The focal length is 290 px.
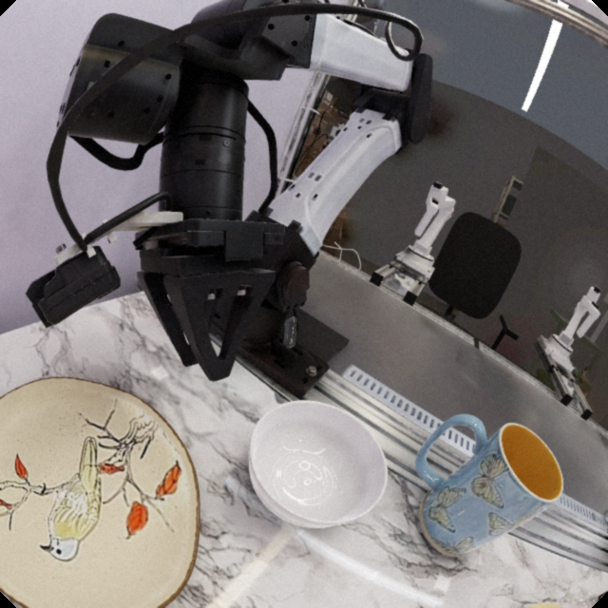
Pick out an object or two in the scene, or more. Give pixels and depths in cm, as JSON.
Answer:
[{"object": "white bowl", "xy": [299, 449], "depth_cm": 23.7}, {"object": "blue mug", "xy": [471, 498], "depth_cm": 16.2}]

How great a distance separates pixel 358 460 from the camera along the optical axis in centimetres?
22.6

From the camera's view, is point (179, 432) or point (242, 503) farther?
point (179, 432)

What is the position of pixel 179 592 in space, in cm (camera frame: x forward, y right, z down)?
(9.4, -7.2, 16.5)

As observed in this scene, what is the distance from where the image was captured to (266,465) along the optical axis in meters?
0.21

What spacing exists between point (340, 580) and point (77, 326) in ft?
1.21

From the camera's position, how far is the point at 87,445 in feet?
0.53

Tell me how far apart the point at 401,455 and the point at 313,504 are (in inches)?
5.19

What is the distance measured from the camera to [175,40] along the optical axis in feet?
0.15

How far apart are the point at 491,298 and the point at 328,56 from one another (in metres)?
1.65

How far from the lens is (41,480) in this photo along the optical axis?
117 mm

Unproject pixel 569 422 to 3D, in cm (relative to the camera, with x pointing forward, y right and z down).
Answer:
(44.9, 65.0, 28.9)

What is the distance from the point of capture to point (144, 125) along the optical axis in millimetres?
119

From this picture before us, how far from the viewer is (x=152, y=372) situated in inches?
10.39

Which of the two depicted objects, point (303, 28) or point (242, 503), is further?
point (242, 503)

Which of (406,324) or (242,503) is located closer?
(242,503)

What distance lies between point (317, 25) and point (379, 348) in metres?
0.44

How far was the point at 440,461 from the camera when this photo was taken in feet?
0.93
